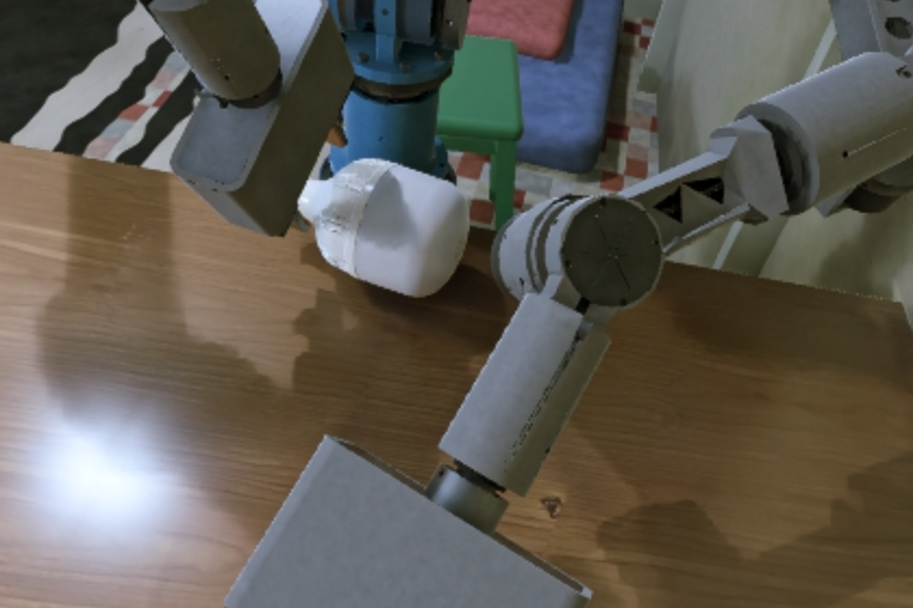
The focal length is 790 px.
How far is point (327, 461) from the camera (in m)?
0.350
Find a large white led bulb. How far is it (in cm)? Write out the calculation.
Position in the image: (383, 211)
Edge pixels: (362, 279), (402, 165)
Span in pixels = sqrt((402 - 362)^2 + (279 - 165)^2) = 121 px
Actual span: about 9.3 cm
Distance = focal length * actual span / span in pixels = 790 * 9.3 / 121 = 60.7 cm
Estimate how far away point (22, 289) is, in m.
0.589
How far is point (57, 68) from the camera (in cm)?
200.6
